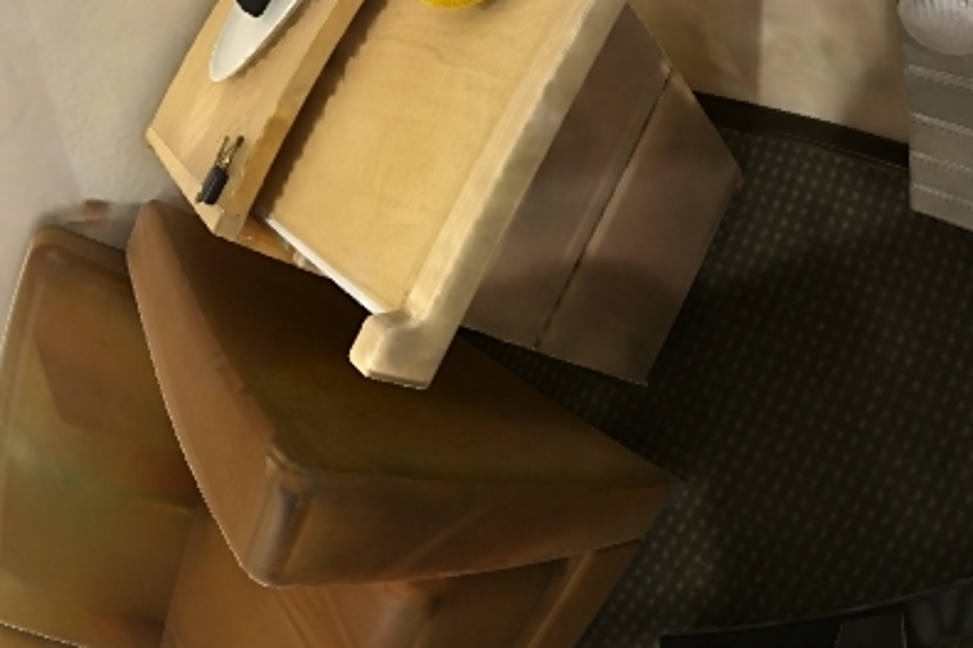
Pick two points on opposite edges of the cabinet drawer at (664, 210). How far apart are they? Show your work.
True size ≈ 37.7 cm
Edges: (588, 366), (709, 120)
Size in pixels = sqrt((709 - 588)^2 + (366 - 120)^2) = 274 px
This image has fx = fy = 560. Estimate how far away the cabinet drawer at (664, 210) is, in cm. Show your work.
Distance from the camera = focal length * true size / size in pixels = 560 * 37.7 / 274 = 77.1 cm
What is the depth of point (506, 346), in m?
1.130
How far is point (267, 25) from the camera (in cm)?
43.6
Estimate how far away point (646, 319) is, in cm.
79.2
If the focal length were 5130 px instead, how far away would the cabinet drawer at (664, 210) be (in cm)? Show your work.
Distance from the camera = focal length * true size / size in pixels = 5130 * 37.7 / 274 = 705.8 cm
